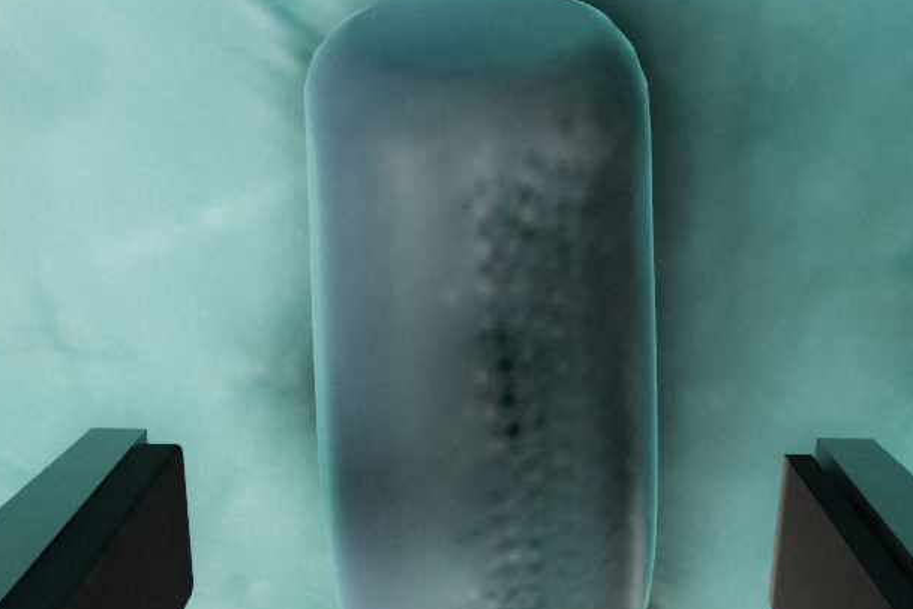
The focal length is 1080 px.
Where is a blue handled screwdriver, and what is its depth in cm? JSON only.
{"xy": [466, 147], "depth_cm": 5.7}
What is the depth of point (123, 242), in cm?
8.3
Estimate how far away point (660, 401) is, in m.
0.10
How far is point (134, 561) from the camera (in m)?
0.07
